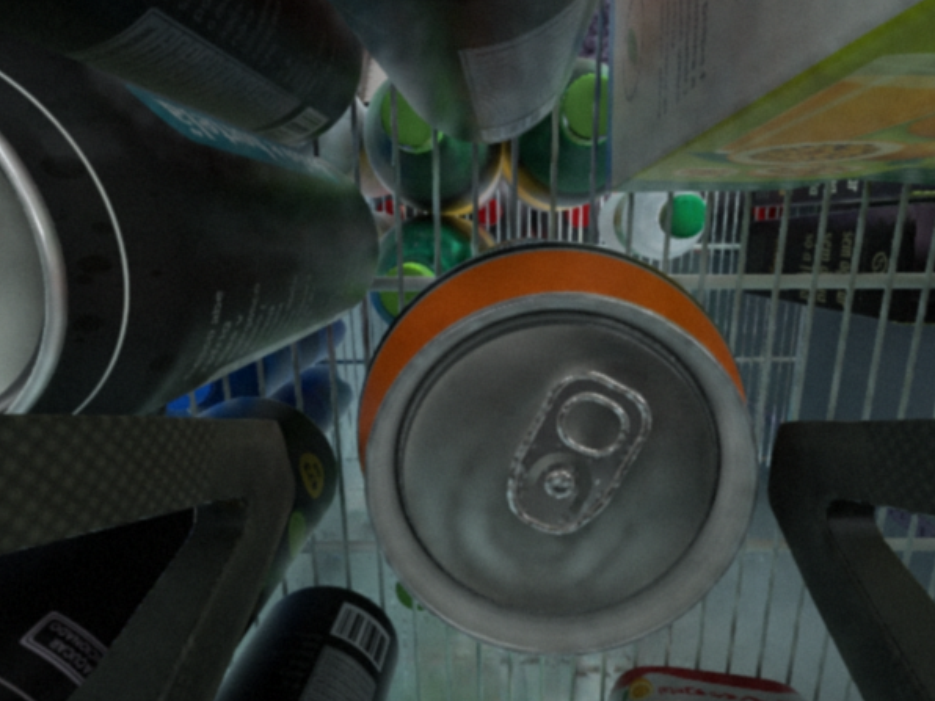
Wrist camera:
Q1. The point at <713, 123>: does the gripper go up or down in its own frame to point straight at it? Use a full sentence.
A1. To aim directly at the point at <713, 123>, the end effector must shift, in its own frame, up.

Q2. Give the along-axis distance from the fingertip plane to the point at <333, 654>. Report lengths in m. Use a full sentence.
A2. Along where the gripper points, the separation between its tips and the point at <333, 654> is 0.097 meters.

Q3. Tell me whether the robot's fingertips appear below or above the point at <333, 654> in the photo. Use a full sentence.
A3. The robot's fingertips appear above the point at <333, 654> in the photo.

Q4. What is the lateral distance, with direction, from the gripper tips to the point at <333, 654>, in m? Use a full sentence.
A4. To line the gripper up with the point at <333, 654>, it needs to move 0.072 meters to the left.

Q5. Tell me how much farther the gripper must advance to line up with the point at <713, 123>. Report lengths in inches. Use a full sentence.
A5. Depth-wise, along the approach, the point at <713, 123> lies in front of the fingers by 1.2 inches.

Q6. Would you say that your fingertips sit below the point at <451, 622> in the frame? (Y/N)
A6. N.

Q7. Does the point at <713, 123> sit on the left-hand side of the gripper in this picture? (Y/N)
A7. N.

